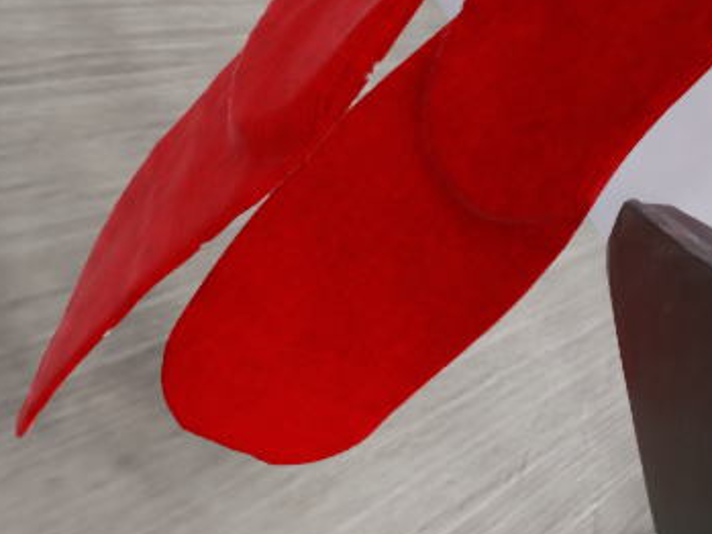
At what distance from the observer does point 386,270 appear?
0.30 meters

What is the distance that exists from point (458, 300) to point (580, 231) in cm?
35.2

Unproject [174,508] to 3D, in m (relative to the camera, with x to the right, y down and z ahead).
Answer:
(-0.056, 0.074, 0.347)

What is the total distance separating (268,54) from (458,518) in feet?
0.81

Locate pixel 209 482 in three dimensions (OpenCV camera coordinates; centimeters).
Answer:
(-4.7, 6.9, 36.1)

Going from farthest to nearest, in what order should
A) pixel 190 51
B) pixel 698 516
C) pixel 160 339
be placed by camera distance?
pixel 190 51 → pixel 160 339 → pixel 698 516

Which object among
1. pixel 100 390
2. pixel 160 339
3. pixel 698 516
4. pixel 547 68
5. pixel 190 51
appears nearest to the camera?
pixel 698 516

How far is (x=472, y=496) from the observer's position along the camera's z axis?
1.449 feet

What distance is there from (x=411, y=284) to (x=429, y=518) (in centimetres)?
15.0

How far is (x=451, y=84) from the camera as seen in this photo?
273 millimetres

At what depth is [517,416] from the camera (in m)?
0.49

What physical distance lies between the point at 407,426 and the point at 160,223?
0.698ft

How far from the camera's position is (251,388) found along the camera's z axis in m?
0.32

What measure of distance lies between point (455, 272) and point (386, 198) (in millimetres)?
26

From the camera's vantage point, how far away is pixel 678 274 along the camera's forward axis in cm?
12.8

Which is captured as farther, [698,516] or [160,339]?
[160,339]

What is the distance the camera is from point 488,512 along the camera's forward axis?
443 mm

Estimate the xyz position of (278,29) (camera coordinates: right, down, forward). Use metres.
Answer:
(-0.016, -0.049, 0.235)

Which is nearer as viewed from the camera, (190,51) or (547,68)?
(547,68)

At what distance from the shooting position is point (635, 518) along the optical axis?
50.6 cm

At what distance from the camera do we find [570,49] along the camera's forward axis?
25.4 centimetres

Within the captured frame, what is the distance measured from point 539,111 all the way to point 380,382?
98mm
